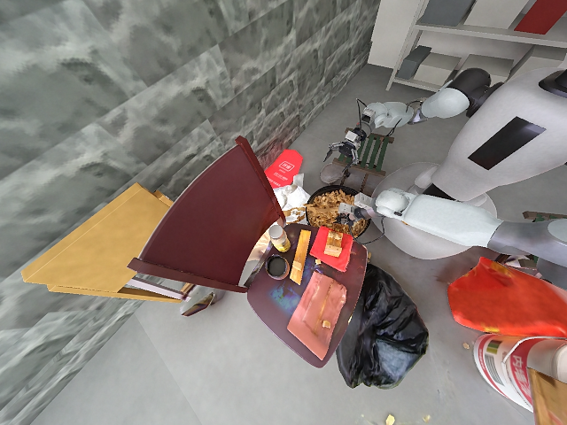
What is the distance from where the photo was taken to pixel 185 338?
1.029m

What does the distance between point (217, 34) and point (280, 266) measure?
3.425 feet

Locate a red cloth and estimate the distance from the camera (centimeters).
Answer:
(343, 260), 71.2 centimeters

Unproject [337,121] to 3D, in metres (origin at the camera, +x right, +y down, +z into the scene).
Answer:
(0.548, -0.928, 1.738)

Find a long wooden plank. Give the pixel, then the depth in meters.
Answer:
(296,278), 0.700 meters

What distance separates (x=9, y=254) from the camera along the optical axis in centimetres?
58.4

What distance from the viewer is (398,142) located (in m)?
1.527

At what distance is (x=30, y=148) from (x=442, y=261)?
1.902m

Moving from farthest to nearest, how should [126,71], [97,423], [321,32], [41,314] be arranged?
[321,32], [97,423], [41,314], [126,71]

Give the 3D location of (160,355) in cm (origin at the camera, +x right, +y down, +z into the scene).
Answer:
(-72.6, 84.6, 100.5)

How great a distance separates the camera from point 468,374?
0.826m

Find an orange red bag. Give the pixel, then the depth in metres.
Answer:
(519,309), 0.762 metres

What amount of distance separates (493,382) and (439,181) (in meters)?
0.951

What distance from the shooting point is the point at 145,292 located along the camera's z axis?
3.019 ft

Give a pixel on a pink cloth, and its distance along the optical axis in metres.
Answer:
[311, 312], 0.649 metres

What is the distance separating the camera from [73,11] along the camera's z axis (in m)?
0.460

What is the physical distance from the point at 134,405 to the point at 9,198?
3.779ft

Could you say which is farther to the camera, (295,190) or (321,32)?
(321,32)

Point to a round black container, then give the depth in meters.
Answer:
[315,197], 0.970 meters

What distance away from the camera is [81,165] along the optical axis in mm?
614

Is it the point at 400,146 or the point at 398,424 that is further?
the point at 400,146

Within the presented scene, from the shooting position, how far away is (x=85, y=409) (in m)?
0.933
